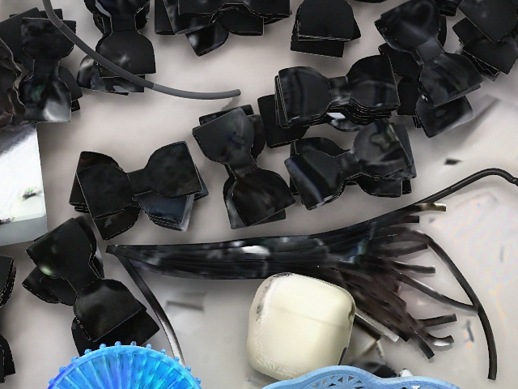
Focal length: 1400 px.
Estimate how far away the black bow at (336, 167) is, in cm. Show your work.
True size: about 6.6 cm
Edges: (294, 186), (400, 141)
Size in pixels = sqrt((400 - 294)^2 + (186 - 141)^2) = 115 px
Depth = focal length * true size / size in pixels = 1400 * 6.6 / 115 = 80.3 cm
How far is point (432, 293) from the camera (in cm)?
79.5
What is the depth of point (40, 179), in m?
0.77
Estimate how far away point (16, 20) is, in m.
0.82
